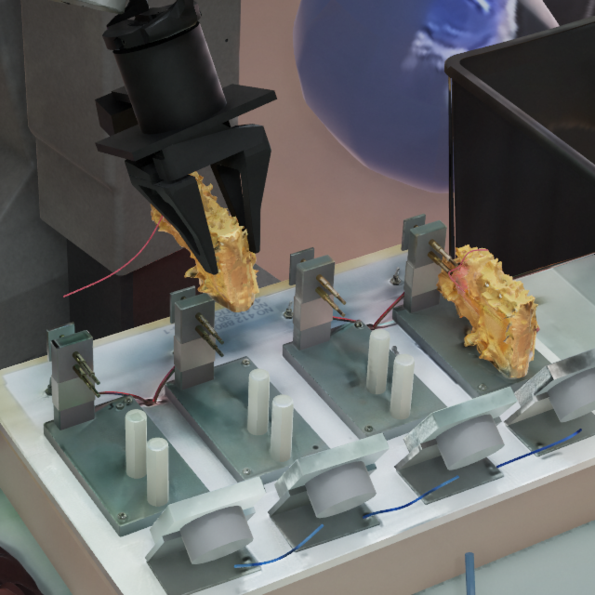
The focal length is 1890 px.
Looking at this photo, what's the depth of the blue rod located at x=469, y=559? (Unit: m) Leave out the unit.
1.27
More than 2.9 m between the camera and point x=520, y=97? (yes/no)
no
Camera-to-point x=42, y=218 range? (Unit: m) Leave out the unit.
2.18
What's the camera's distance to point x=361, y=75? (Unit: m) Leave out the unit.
2.89
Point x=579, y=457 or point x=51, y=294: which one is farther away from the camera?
point x=51, y=294
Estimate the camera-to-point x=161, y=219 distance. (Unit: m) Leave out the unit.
1.27
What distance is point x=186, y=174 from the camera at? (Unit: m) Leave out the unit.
1.17
